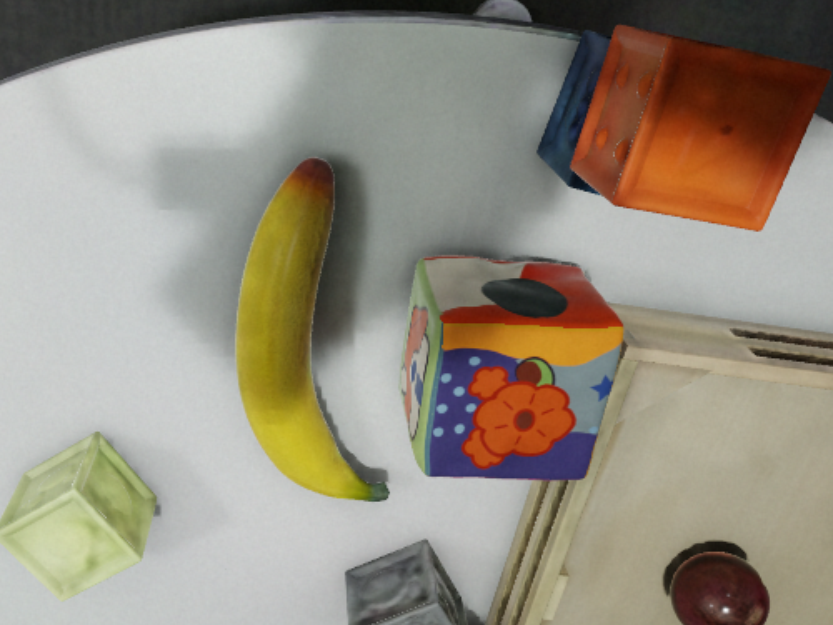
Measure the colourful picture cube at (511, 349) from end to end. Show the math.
Physical size ≈ 9.9 cm
Opposite edges: (502, 479), (518, 261)
Apparent size = √((518 - 502)² + (479 - 261)²) = 219 px
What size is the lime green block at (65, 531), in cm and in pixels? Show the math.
Physical size ≈ 7.5 cm
Opposite edges: (25, 568), (134, 470)
Apparent size = √((134 - 25)² + (568 - 470)²) = 147 px
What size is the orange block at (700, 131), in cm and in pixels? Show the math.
Physical size ≈ 7.3 cm
Opposite edges: (589, 106), (795, 154)
Apparent size = √((795 - 589)² + (154 - 106)²) = 212 px
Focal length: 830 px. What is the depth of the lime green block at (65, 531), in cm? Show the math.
Distance from the camera = focal length · physical size / apparent size = 830 · 7.5 / 147 = 42.3 cm
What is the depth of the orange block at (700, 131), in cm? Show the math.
Distance from the camera = focal length · physical size / apparent size = 830 · 7.3 / 212 = 28.6 cm
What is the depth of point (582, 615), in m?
0.511
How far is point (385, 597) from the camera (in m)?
0.464
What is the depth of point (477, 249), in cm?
40.1
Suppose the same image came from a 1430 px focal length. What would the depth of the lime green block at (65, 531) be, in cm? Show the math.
Distance from the camera = focal length · physical size / apparent size = 1430 · 7.5 / 147 = 73.0 cm
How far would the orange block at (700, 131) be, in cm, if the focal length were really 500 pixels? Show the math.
Distance from the camera = focal length · physical size / apparent size = 500 · 7.3 / 212 = 17.2 cm
